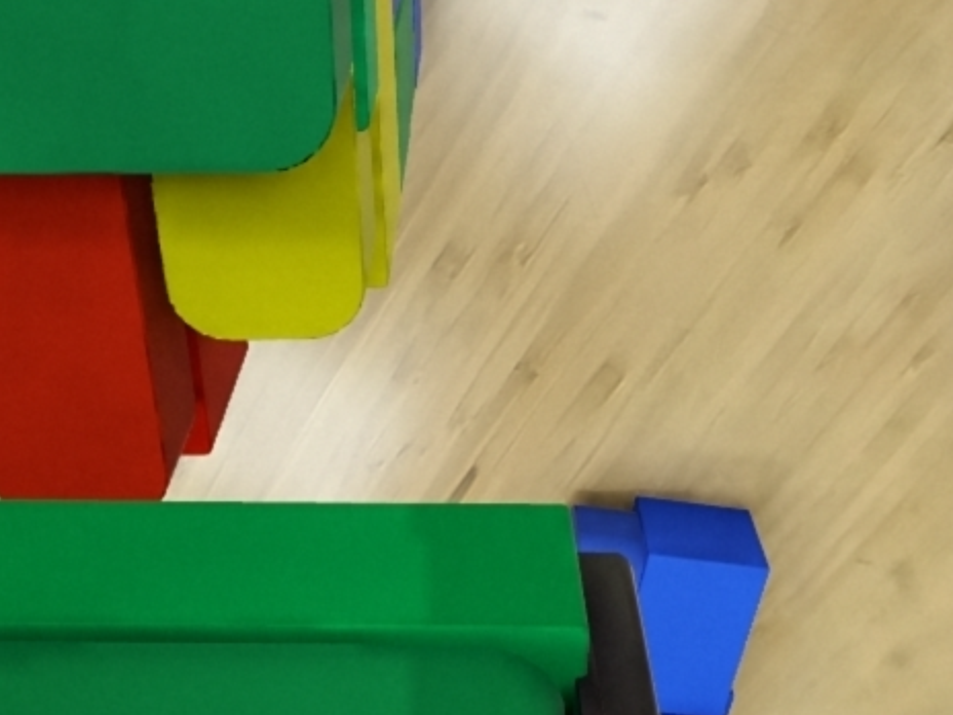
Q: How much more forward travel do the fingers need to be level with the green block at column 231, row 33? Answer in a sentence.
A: Ignoring sideways offset, the green block at column 231, row 33 is ahead of the fingertips along the gripper's axis by 28 millimetres.
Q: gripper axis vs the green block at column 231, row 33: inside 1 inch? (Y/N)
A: N
